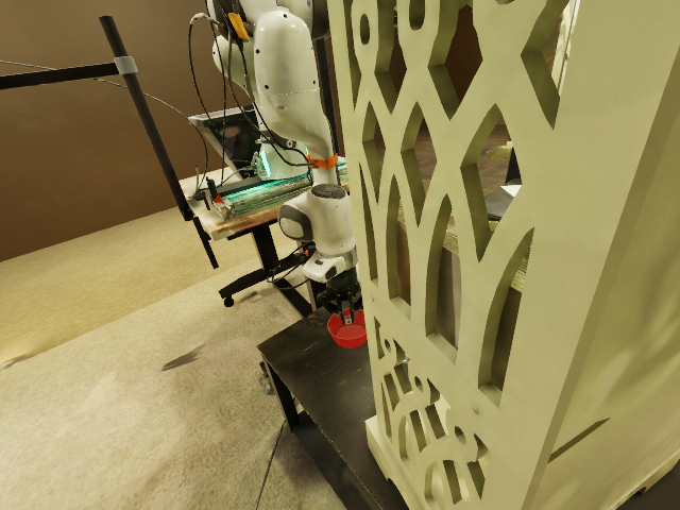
point (530, 31) range from camera:
0.115 m
point (319, 187) behind point (417, 318) (depth):
0.354 m
distance camera to point (347, 22):
0.229 m
closer to camera (point (114, 419) vs point (483, 11)):
Point (483, 11)
estimated depth of point (81, 346):
1.583 m
point (417, 318) / point (347, 22) distance:
0.238 m
